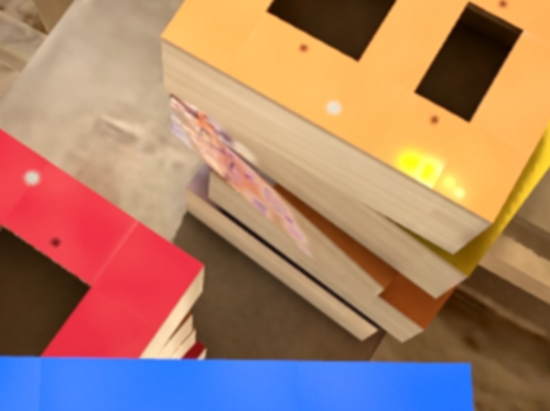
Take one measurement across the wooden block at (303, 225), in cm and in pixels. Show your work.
Real size ≈ 11.2 cm
Edge pixels: (170, 118), (382, 289)
Size in the image = sqrt((382 - 170)^2 + (289 - 118)^2) = 272 px
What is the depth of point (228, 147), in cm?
32.5
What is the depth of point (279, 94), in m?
0.249
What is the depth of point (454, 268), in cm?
27.6
